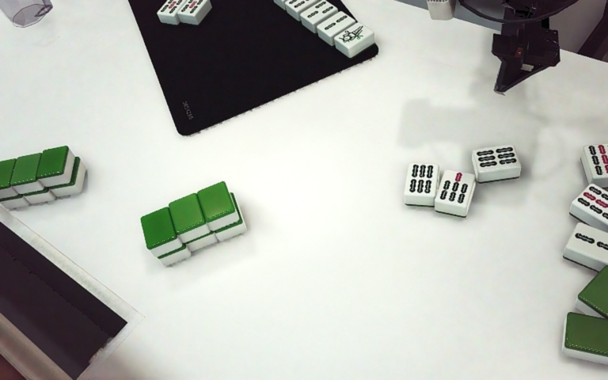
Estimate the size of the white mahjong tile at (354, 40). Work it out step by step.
True span ≈ 5.1 cm
Edge pixels: (338, 51), (371, 30)
Span in the image = √((371 − 338)² + (51 − 30)²) = 39 px
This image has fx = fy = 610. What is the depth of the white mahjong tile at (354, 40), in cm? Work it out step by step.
Distance from the camera = focal length × true span / span in the image = 610 × 5.1 / 39 = 79.8 cm
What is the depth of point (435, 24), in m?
0.83
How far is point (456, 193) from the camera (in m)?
0.63
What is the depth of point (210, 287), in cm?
64.3
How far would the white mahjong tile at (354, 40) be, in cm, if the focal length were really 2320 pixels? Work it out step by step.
Distance from the camera = focal length × true span / span in the image = 2320 × 5.1 / 39 = 303.4 cm
